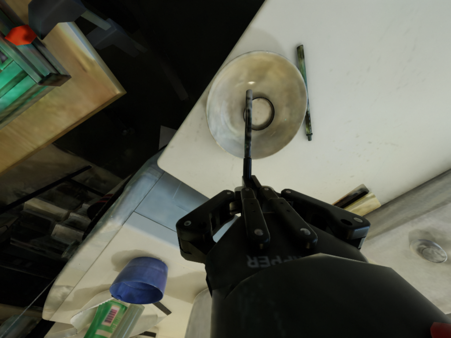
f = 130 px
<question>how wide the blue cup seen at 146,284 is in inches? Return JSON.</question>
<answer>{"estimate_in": 3.9}</answer>
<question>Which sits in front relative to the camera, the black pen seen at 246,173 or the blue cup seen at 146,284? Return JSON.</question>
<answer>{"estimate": "black pen"}</answer>
